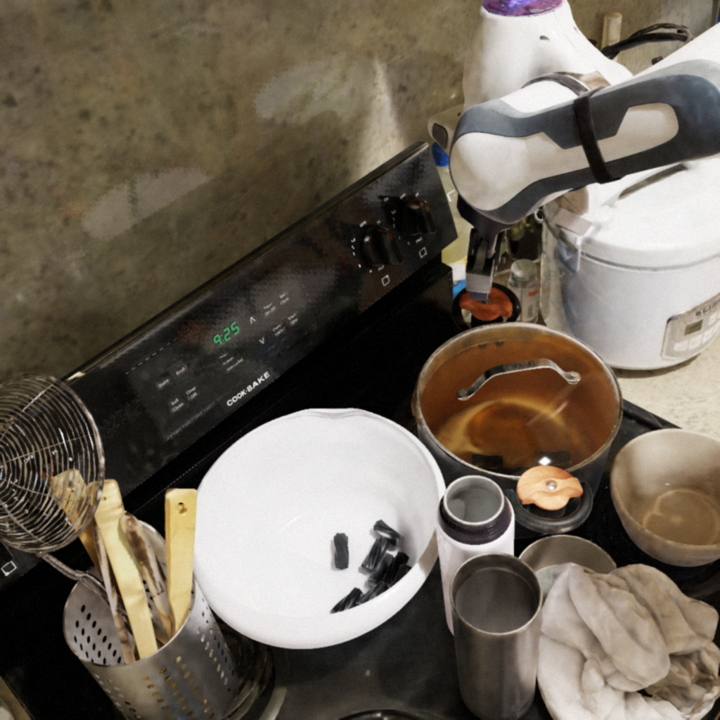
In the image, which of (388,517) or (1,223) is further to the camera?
(388,517)

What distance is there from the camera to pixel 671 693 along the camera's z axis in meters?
0.767

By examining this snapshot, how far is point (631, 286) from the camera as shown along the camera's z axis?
1026mm

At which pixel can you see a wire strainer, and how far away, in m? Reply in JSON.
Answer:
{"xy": [100, 454], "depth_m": 0.688}

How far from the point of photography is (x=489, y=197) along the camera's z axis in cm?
65.1

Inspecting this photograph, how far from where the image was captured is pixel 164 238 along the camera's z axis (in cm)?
92.1

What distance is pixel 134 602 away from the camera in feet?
2.436

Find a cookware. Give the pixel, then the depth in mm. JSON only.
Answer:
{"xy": [543, 410], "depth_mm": 865}

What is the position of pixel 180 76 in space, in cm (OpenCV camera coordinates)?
(-18.9, -29.8, 85.0)

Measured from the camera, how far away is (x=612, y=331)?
108.9cm

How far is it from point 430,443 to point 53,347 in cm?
42.2

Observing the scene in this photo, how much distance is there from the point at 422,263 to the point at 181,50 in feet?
1.337

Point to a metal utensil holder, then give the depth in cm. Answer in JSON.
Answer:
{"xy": [189, 645], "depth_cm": 71.7}

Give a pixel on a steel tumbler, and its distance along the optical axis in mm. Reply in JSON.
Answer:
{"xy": [486, 586], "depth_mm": 754}

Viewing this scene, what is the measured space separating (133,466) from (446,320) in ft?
1.786

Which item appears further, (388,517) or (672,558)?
(388,517)

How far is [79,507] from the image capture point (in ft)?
2.387

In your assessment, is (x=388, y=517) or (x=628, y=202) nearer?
(x=388, y=517)

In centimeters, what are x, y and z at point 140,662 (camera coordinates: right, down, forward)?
(-18.6, 25.6, 68.3)

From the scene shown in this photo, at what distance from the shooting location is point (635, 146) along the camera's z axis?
1.773 feet

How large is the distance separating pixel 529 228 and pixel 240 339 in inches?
23.72
